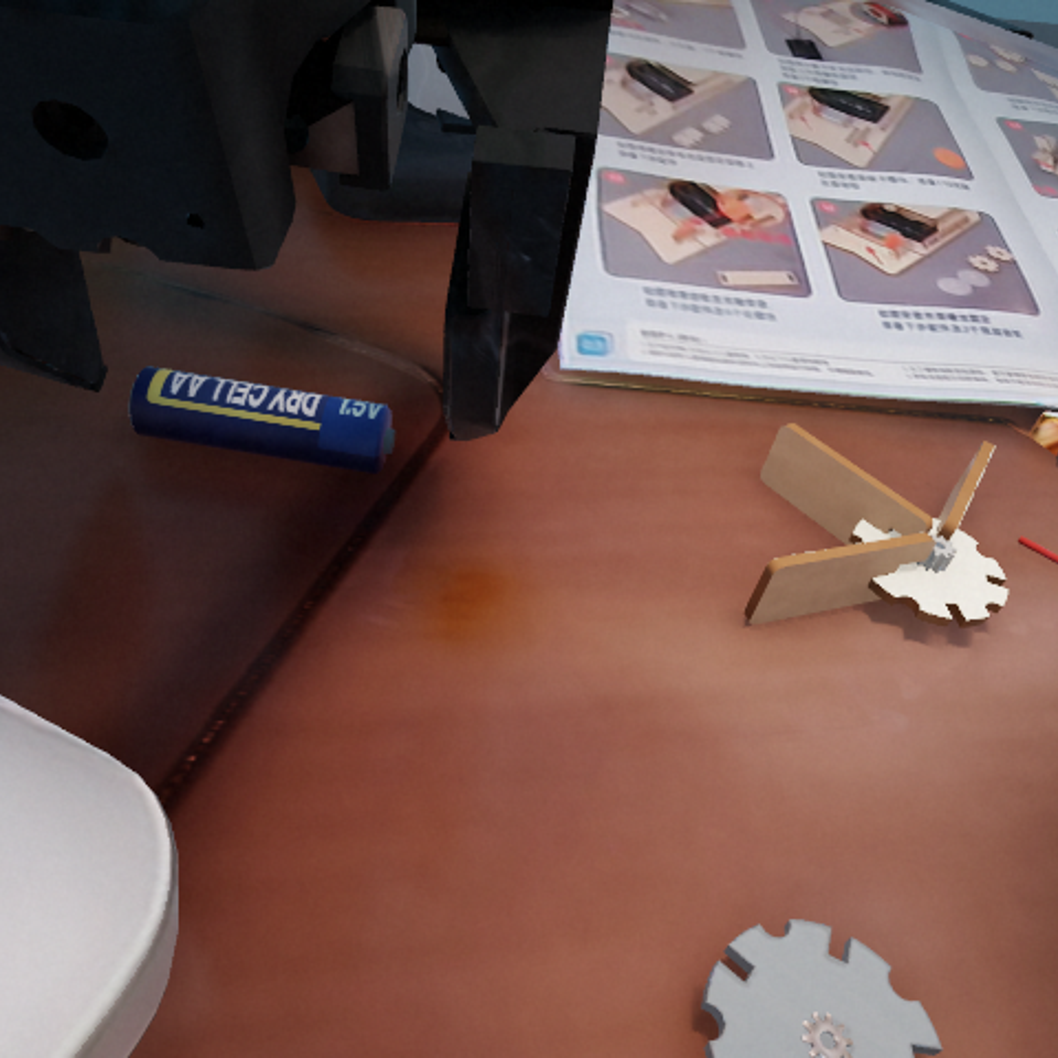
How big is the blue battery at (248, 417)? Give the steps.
True size ≈ 5.1 cm
Edge pixels: (130, 398), (394, 441)
Size in pixels = √((394 - 130)² + (441 - 398)²) = 267 px
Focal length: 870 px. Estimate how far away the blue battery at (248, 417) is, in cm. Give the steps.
Distance from the camera = focal length × true size / size in pixels = 870 × 5.1 / 267 = 16.6 cm
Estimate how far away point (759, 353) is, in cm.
21.5
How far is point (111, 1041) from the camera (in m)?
0.084
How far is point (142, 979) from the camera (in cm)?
8.4
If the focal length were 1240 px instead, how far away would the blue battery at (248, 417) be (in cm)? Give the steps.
Distance from the camera = focal length × true size / size in pixels = 1240 × 5.1 / 267 = 23.7 cm
